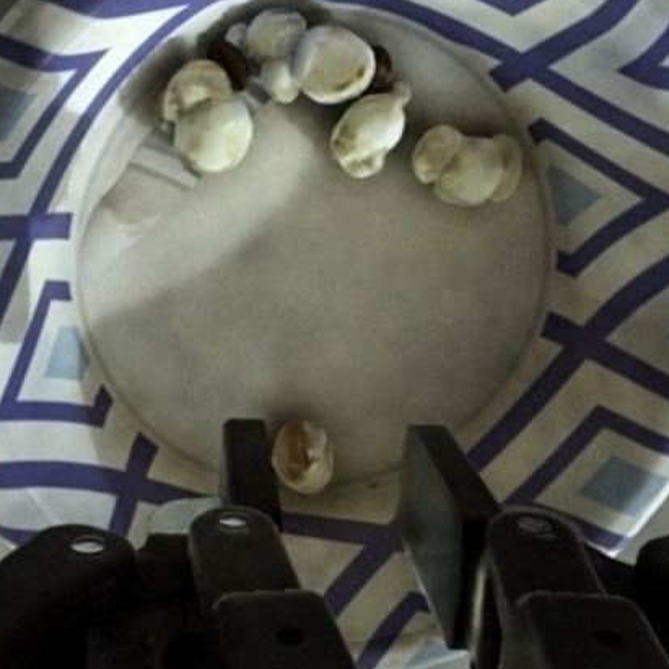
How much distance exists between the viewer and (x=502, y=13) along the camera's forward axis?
0.172 meters

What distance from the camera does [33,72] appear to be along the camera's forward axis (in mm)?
146

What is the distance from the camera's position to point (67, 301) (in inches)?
7.46

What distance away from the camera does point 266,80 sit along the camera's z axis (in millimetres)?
178

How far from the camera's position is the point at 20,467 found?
166mm

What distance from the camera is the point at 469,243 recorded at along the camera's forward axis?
7.97 inches

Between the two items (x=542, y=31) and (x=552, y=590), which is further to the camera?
(x=542, y=31)

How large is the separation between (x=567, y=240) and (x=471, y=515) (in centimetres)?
8.6

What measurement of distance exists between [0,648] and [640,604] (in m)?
0.078

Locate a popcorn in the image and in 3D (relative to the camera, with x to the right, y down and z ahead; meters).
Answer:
(311, 469), at (-0.005, 0.028, 0.197)

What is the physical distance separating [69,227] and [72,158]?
0.015 metres

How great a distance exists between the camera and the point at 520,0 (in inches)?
6.53

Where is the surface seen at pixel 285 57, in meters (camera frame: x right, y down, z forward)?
(-0.009, -0.053, 0.177)

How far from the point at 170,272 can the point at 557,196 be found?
82mm

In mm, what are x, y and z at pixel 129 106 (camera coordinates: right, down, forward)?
(-41, -45, 182)

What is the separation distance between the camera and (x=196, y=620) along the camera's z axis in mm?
116
